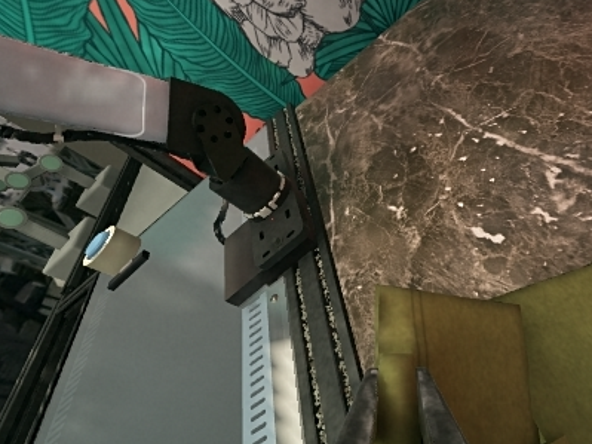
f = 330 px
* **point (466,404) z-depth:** 104 millimetres
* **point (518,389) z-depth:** 109 millimetres
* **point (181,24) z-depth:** 630 millimetres
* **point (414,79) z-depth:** 427 millimetres
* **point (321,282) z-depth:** 347 millimetres
